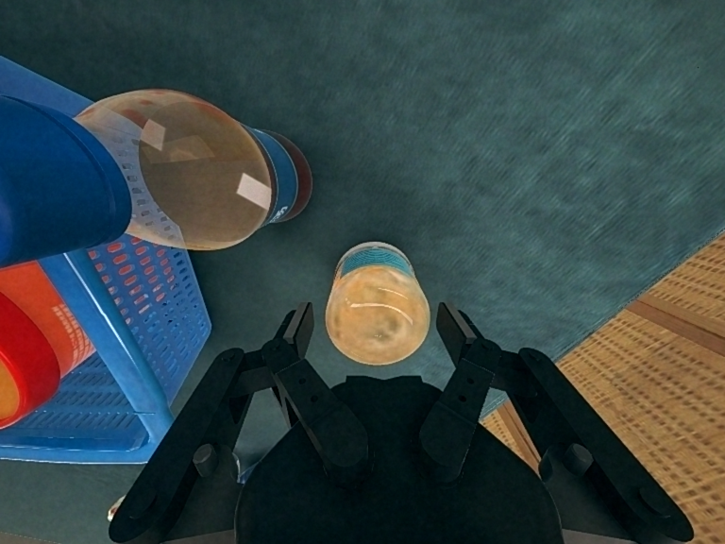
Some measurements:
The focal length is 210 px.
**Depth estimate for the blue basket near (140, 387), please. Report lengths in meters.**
It's roughly 0.126 meters from the lens.

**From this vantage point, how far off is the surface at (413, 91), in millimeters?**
Close to 155 millimeters.

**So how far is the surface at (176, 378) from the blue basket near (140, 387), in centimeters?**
Just about 5.3 centimeters.

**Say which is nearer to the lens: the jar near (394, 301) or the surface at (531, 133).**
The jar near (394, 301) is nearer the lens.

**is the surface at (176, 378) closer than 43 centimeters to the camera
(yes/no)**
Yes

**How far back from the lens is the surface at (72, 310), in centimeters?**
10.5 centimeters from the camera.

